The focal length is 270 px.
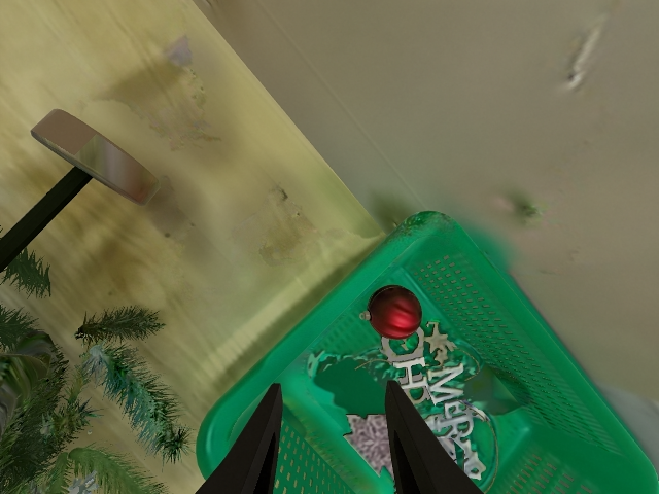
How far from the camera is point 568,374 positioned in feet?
0.783

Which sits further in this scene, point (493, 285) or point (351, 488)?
point (351, 488)

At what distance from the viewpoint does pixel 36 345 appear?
220 mm

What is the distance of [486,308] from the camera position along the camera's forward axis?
25.2cm

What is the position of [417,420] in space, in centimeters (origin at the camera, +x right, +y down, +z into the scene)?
(2.6, 5.0, 7.8)

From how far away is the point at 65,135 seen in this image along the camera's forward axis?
156 millimetres

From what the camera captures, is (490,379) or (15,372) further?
(490,379)

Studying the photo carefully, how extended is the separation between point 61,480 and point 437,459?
0.275 m

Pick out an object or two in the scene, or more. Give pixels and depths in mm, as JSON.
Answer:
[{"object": "small green artificial tree", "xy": [28, 357], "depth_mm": 186}, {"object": "red ball ornament", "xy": [390, 322], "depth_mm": 248}, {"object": "flat ornament", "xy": [440, 340], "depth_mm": 308}]

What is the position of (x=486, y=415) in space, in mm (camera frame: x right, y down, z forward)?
(187, 200, 319)

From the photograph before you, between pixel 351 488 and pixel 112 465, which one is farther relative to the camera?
pixel 351 488

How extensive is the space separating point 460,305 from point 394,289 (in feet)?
0.252

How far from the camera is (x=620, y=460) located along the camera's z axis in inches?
10.08

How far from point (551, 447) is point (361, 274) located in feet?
1.074

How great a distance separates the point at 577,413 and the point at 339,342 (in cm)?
23.7

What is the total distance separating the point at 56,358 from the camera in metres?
0.222

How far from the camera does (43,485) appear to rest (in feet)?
0.528

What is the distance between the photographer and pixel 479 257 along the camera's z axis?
0.747 feet
